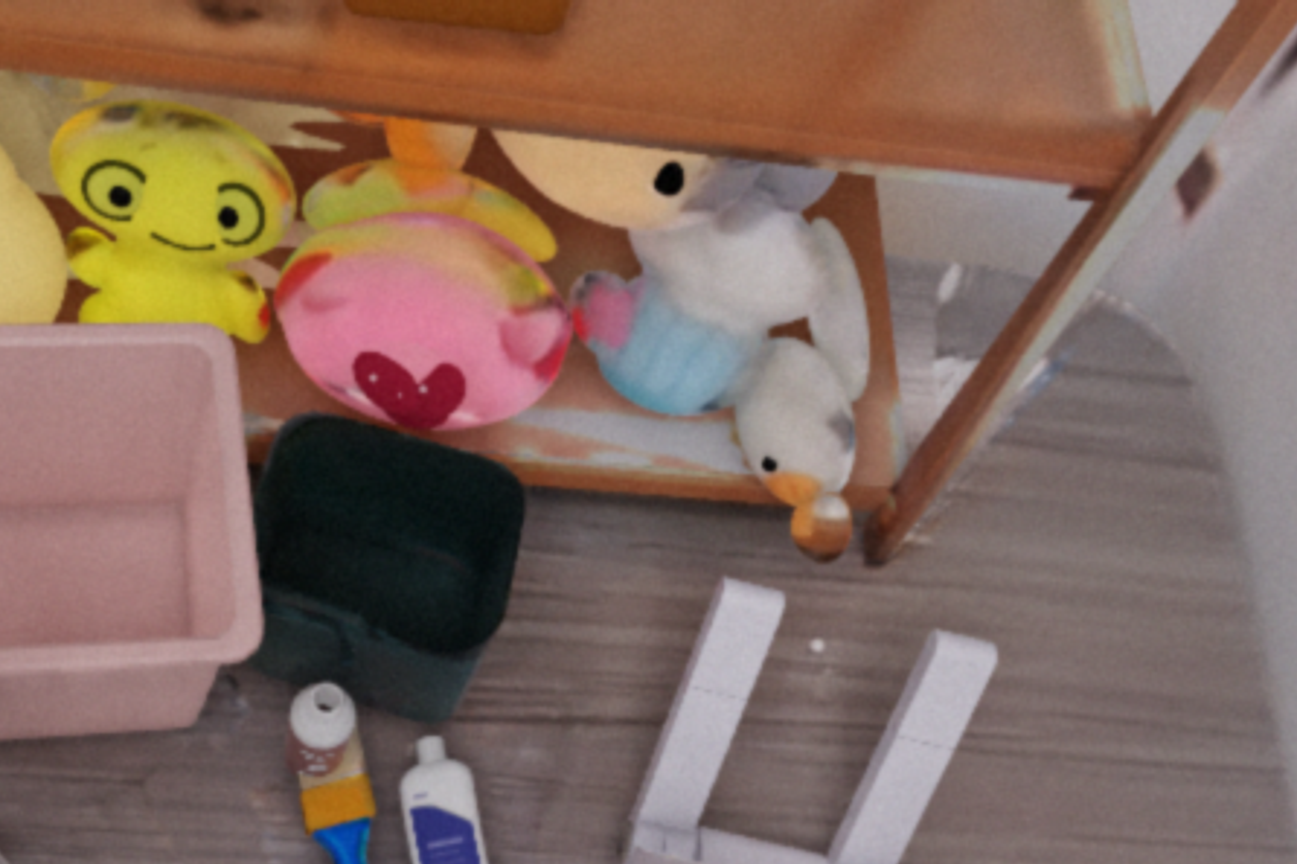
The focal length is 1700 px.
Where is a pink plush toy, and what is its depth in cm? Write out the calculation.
Position in the image: (370, 327)
Edge pixels: (293, 255), (569, 341)
Size in the image = √((569 - 293)² + (341 - 255)²) = 289 px
Real size ≈ 18.6 cm
Distance = focal length × real size / size in the image = 1700 × 18.6 / 289 = 109.4 cm
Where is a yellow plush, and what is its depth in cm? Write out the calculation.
Position in the image: (164, 170)
Edge pixels: (72, 205), (287, 231)
Size in the image = √((287 - 72)² + (231 - 205)²) = 217 px
Real size ≈ 13.5 cm
Distance = focal length × real size / size in the image = 1700 × 13.5 / 217 = 105.8 cm
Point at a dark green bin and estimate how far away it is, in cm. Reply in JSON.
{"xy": [353, 536], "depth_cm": 116.2}
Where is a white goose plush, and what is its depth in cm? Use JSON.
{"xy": [806, 432], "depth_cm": 113.8}
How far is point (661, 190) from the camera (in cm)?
106.3
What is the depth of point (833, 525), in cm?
115.2
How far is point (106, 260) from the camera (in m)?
1.090
